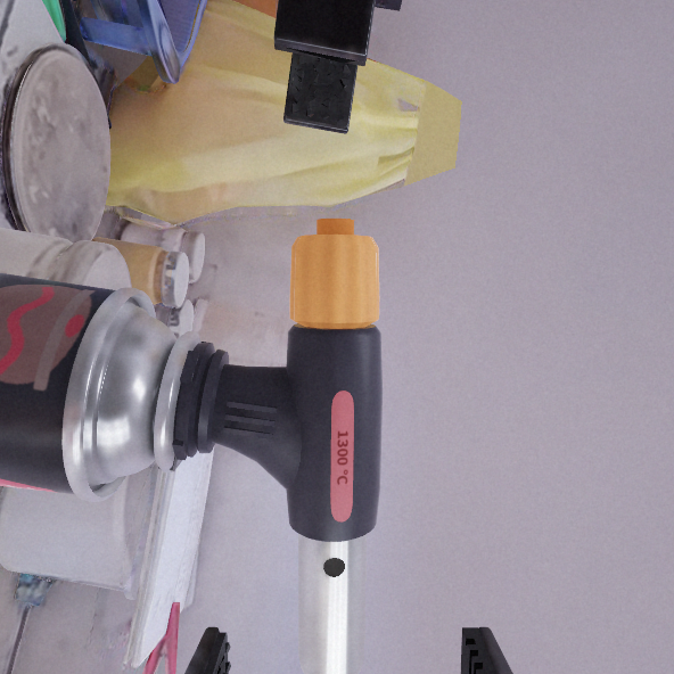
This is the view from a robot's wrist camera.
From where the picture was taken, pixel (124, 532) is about 38.7 cm away.
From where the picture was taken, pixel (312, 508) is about 15.3 cm away.
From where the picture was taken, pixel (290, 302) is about 15.7 cm away.
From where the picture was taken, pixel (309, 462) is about 15.1 cm away.
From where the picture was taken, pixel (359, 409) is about 14.9 cm away.
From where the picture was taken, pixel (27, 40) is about 31.6 cm away.
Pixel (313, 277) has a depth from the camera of 14.6 cm.
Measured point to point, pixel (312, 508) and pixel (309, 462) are 1.4 cm apart.
